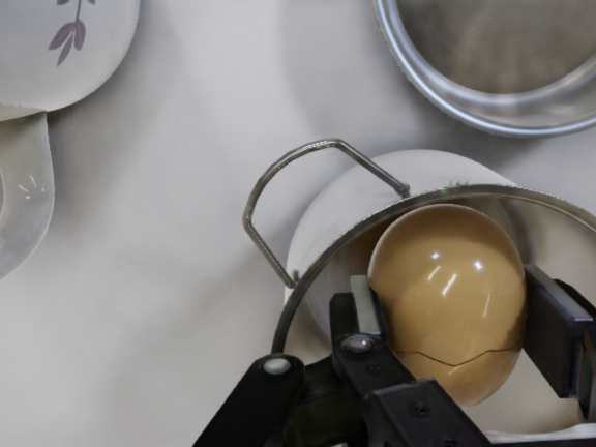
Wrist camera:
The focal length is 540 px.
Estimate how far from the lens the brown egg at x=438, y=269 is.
Approx. 134 mm
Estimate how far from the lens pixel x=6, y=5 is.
Approx. 97 mm
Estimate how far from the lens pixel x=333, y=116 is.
Approx. 181 mm
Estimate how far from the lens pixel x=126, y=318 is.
Approx. 202 mm
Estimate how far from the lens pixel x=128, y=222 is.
Approx. 192 mm
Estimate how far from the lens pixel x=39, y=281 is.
Approx. 198 mm
